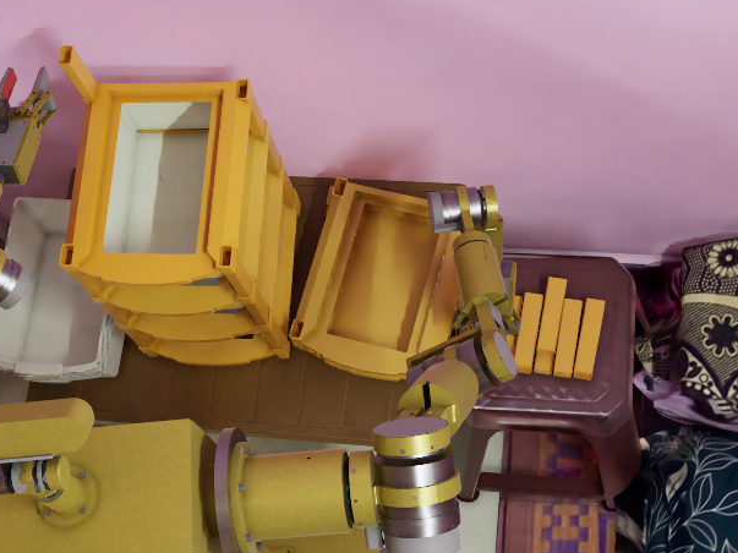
How far is pixel 32,485 from me, looking through this camera?
1.41 metres.
Determine the additional camera distance of pixel 214,301 over pixel 298,454.
0.59 metres.
From the camera's viewpoint, is pixel 417,126 closer in than pixel 497,488?
Yes.
How far into the scene is the yellow post at 557,294, counting from the camera?
2.36 metres.
If you measured straight from pixel 32,485 to the yellow post at 557,294 with a ruler, what would you get?
1.20 metres.
What's the distance from my viewpoint to pixel 734,153?
2.33 metres.
